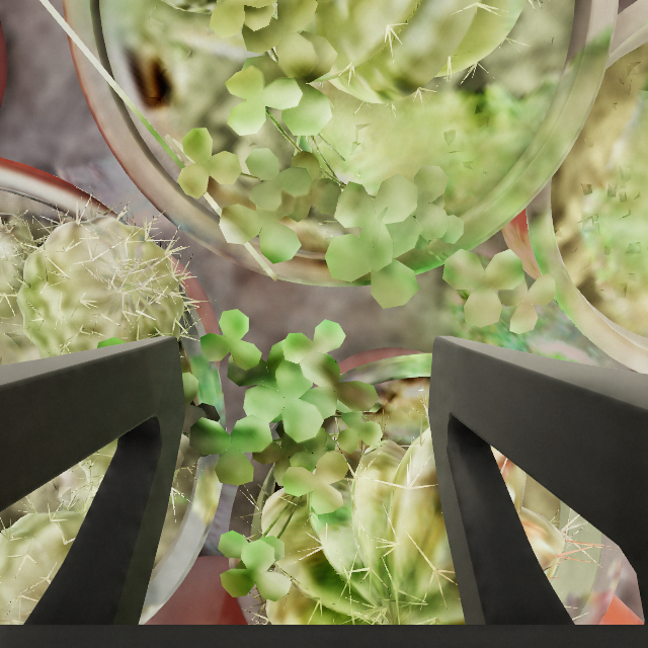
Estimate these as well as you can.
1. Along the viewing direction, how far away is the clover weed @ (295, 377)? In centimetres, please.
I'd estimate 10.7 cm.
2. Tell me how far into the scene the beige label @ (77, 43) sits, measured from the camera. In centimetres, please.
The camera is 9.4 cm from the beige label @ (77, 43).
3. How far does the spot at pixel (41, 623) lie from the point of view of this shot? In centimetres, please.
I'd estimate 6.9 cm.
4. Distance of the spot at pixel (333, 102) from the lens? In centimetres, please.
I'd say 13.1 cm.
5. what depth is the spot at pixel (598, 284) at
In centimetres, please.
Approximately 16.0 cm.
